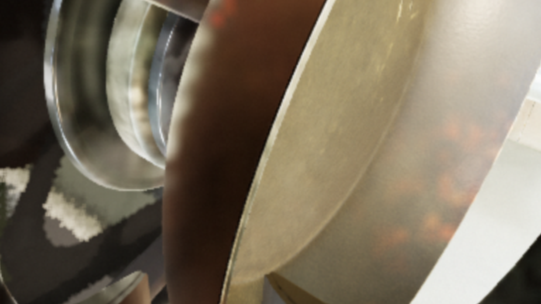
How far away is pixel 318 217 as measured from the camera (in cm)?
23.2

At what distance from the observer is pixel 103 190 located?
0.707ft

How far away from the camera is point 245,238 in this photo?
0.187 metres

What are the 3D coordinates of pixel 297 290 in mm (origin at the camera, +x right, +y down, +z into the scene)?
(5, 25, 109)

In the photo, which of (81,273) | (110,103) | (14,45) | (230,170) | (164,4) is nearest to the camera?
(230,170)

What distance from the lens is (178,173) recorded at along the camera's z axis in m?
0.111

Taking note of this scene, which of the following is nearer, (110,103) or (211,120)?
(211,120)

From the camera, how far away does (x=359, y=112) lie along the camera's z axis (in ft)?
0.726

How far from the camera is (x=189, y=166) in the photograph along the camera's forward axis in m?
0.106

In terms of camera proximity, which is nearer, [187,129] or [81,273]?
[187,129]

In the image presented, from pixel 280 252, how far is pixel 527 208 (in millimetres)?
539

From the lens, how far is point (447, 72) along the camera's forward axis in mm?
255

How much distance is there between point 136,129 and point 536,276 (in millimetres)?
166

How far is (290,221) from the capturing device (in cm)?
21.1

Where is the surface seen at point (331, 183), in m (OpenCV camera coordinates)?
(0.022, 0.012, 0.228)

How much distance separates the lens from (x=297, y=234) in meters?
0.222

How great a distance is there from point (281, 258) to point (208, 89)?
12.7 centimetres

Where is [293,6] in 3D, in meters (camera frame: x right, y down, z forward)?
(0.003, -0.021, 0.090)

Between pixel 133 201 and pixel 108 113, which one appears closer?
pixel 108 113

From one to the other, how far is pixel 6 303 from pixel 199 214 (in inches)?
3.32

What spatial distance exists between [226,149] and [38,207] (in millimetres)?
120

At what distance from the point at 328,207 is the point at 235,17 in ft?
0.473

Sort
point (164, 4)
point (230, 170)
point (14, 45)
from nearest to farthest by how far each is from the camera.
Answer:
point (230, 170) < point (164, 4) < point (14, 45)
